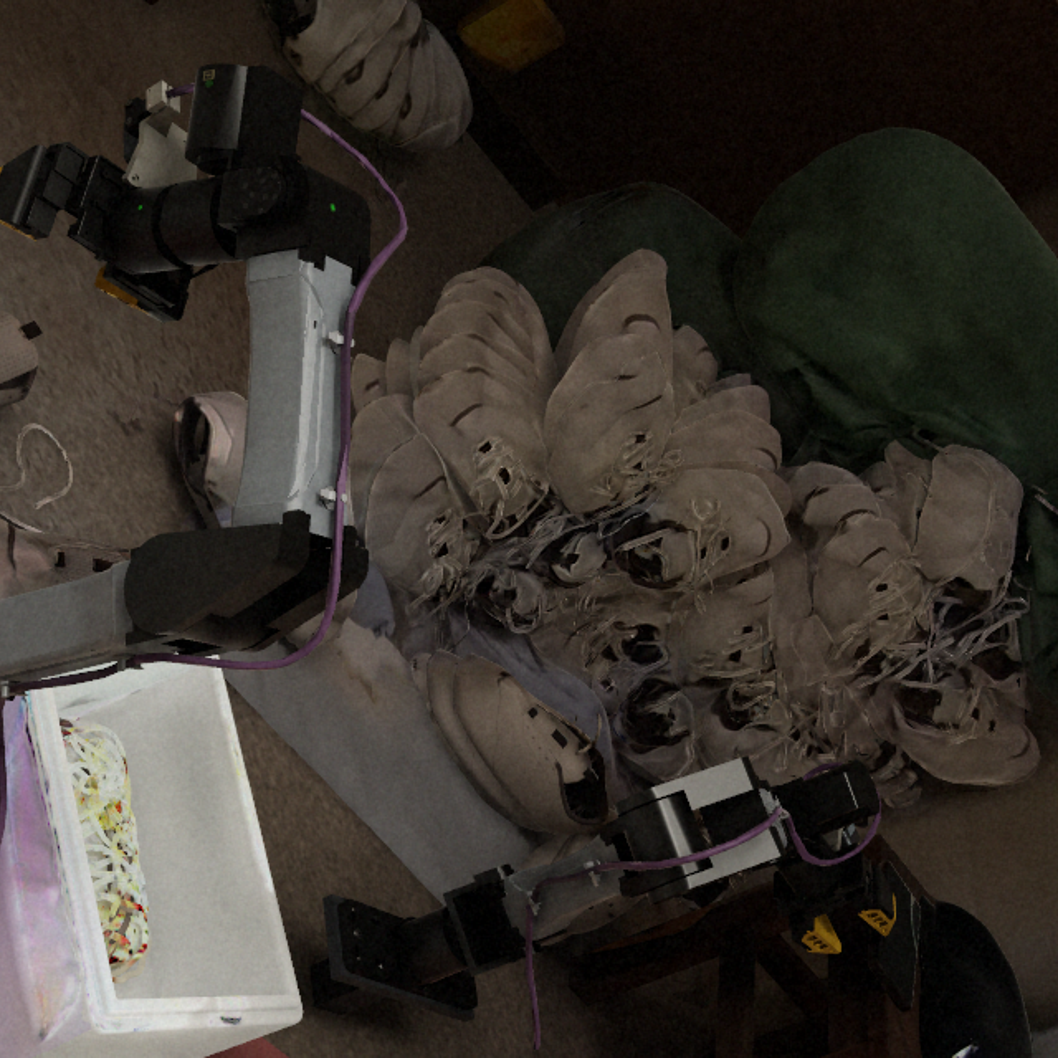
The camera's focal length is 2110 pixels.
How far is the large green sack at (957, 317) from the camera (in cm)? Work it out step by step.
Actual size ≈ 36.3 cm
Opposite edges: (808, 423), (1051, 251)
Size in the image = √((1051 − 808)² + (423 − 251)²) = 298 px
Depth = focal length × actual size ÷ size in the image = 2110 × 36.3 ÷ 298 = 257.0 cm
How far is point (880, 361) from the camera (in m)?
2.519
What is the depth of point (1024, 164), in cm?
342.0
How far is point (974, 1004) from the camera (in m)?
2.241
